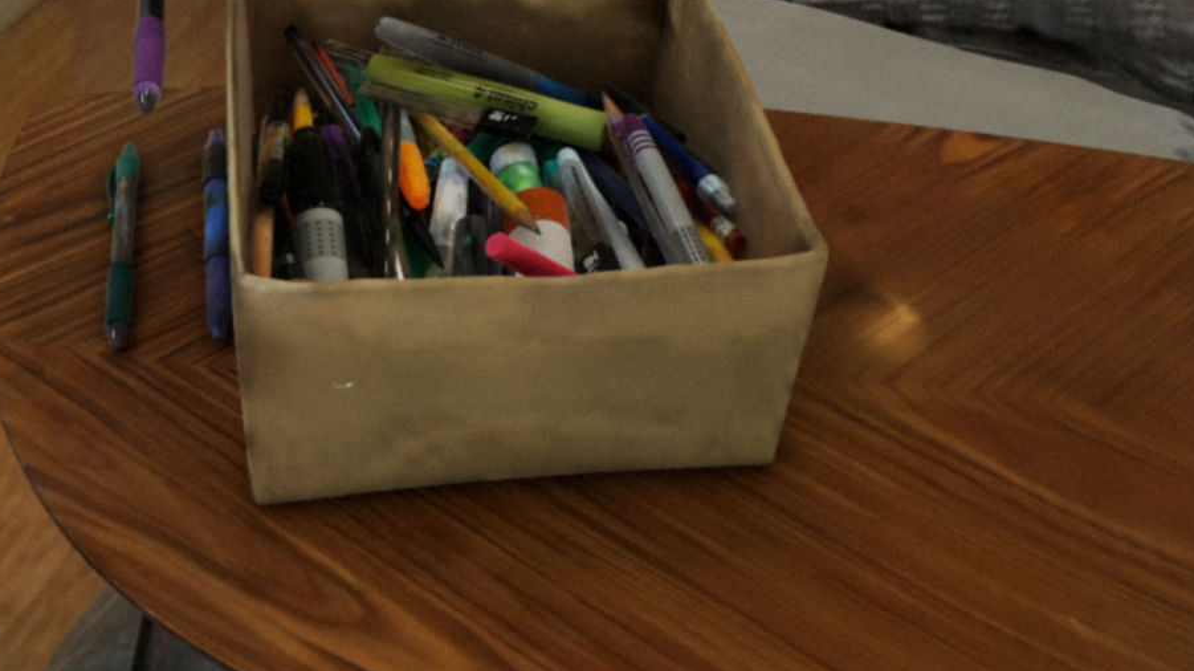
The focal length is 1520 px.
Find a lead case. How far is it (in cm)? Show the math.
Position in the image: (514, 125)
Opposite edges: (357, 87), (532, 130)
Size in the image = √((532 - 357)² + (130 - 87)²) = 180 px
Actual size ≈ 8.0 cm
Distance from the camera = focal length · actual size / size in the image = 1520 · 8.0 / 180 = 67.6 cm
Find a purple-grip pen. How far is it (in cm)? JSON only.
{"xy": [149, 92], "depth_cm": 49.3}
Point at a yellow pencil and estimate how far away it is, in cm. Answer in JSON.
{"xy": [506, 198], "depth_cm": 59.7}
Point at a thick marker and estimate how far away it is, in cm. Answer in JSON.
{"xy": [326, 224], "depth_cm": 58.7}
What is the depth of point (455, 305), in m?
0.499
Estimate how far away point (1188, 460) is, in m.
0.608
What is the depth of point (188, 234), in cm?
66.9
